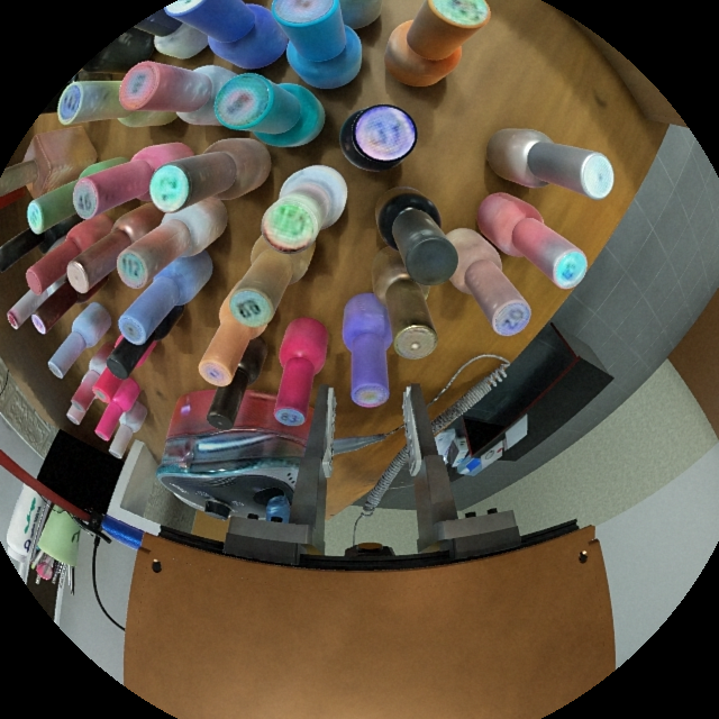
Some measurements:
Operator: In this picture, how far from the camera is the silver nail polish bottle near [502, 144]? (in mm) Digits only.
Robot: 93
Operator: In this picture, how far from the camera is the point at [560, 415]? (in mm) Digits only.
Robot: 1273
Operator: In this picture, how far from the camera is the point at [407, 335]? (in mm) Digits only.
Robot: 108
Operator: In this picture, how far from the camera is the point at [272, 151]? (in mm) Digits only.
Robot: 115
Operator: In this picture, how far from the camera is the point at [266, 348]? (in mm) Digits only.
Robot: 206
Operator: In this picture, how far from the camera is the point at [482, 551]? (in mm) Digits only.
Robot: 64
